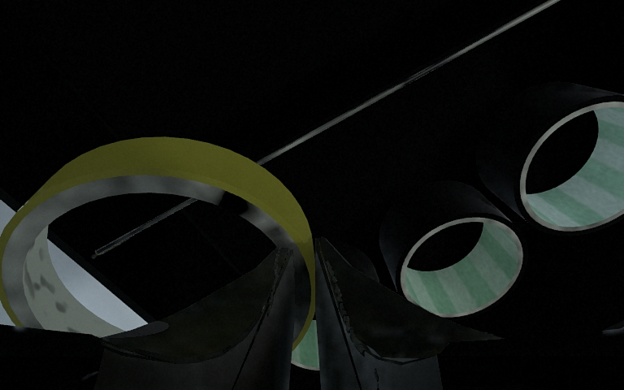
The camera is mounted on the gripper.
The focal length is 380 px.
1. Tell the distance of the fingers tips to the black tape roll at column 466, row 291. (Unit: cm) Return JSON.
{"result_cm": 20.9}
